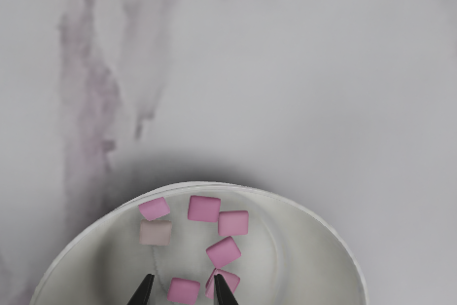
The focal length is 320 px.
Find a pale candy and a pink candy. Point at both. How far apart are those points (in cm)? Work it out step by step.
Pale candy: pixel (160, 231), depth ~ 14.6 cm
Pink candy: pixel (188, 296), depth ~ 15.4 cm
Gap in the image plane ~ 3.5 cm
Depth gap = 15.4 - 14.6 = 0.8 cm
Straight-line distance = sqrt(gap in the image plane**2 + depth gap**2) = sqrt(3.5**2 + 0.8**2) = 3.6 cm
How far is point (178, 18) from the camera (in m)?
0.136
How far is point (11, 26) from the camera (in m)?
0.130
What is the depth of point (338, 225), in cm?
16.4
